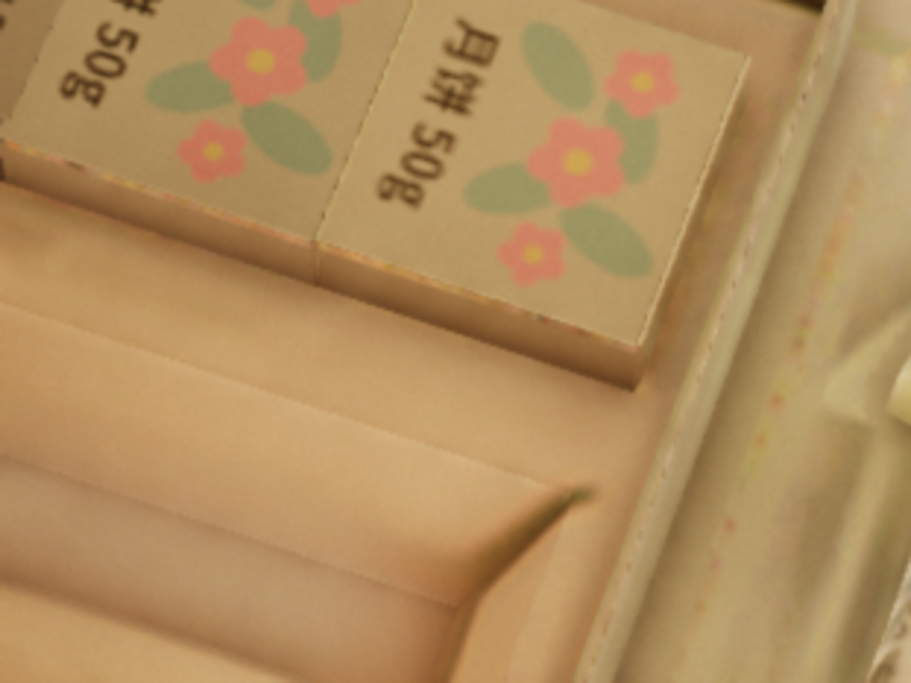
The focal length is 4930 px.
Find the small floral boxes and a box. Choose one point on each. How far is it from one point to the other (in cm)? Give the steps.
Small floral boxes: at (578, 165), depth ≈ 125.7 cm
Box: at (224, 51), depth ≈ 126.6 cm
Difference across the image ≈ 9.6 cm
Depth difference = 126.6 − 125.7 = 0.9 cm
Distance = √(difference across the image² + depth difference²) = √(9.6² + 0.9²) = 9.6 cm
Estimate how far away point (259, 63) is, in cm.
126.5
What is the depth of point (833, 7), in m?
1.270
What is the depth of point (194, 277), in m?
1.268
